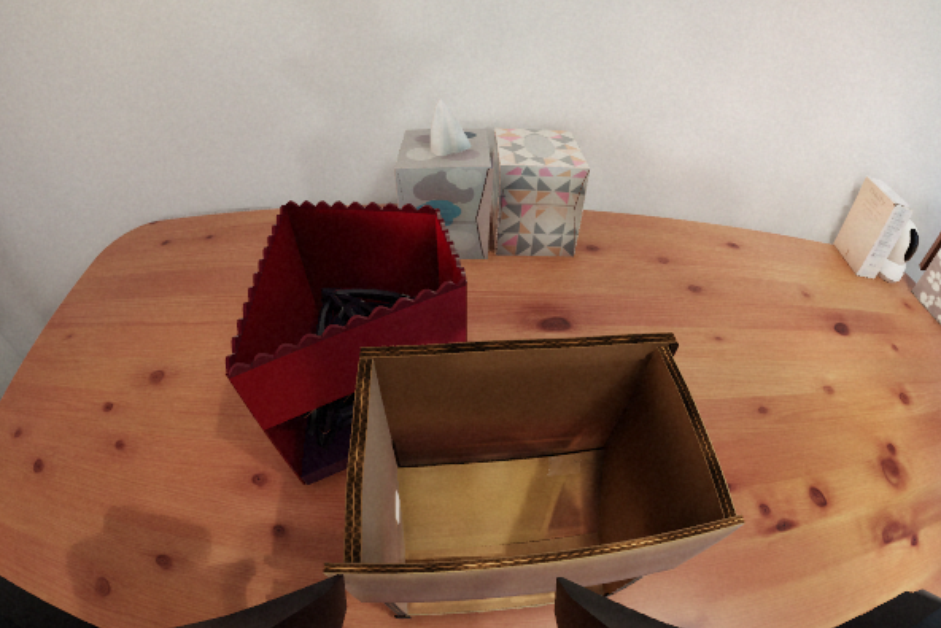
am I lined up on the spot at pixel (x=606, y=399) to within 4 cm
no
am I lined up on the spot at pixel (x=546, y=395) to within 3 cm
no
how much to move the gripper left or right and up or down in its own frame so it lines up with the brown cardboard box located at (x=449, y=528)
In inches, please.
left by 0.3 in, down by 2.1 in
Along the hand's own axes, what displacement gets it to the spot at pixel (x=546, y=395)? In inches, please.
right by 1.8 in, up by 1.6 in, forward by 5.1 in
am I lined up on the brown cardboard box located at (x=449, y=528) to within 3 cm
no
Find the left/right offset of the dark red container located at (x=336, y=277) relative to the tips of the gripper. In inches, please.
left by 4.5 in
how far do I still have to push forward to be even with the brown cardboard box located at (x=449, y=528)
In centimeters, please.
roughly 18.7 cm
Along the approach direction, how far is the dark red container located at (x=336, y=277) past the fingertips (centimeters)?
roughly 28.7 cm
